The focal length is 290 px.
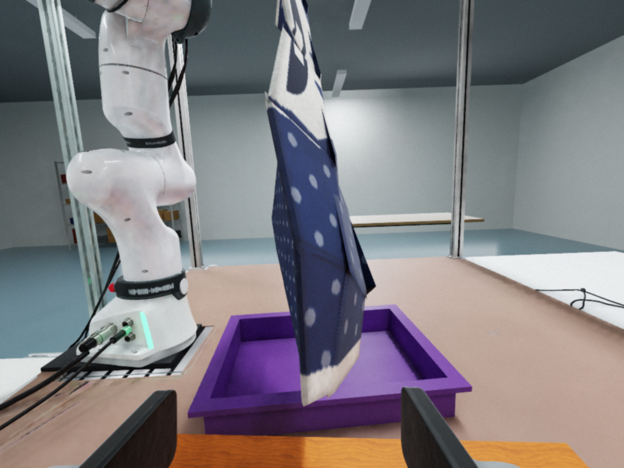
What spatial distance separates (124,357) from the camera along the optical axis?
54.8 cm

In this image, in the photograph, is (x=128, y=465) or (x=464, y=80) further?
(x=464, y=80)

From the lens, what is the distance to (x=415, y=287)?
0.94 meters

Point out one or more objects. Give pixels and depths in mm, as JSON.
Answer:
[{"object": "polka dot cloth", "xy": [330, 251], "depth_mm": 156}]

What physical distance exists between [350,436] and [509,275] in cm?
93.3

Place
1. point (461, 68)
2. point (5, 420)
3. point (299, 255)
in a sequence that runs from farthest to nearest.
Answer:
point (461, 68)
point (5, 420)
point (299, 255)

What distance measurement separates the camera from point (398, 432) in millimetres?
393

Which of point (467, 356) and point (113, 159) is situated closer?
point (113, 159)

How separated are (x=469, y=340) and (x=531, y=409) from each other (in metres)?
0.19

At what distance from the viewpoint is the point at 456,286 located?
0.94 m

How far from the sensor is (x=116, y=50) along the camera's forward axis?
49.0cm

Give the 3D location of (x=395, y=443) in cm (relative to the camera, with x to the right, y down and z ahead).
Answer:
(8.5, 21.3, 29.6)

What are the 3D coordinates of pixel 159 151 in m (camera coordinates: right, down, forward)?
(-0.303, -0.164, 0.575)

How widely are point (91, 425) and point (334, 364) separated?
48.1cm

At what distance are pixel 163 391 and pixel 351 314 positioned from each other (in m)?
0.11

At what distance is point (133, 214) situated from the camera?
20.40 inches

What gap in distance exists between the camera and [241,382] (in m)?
0.50

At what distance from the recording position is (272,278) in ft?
3.60
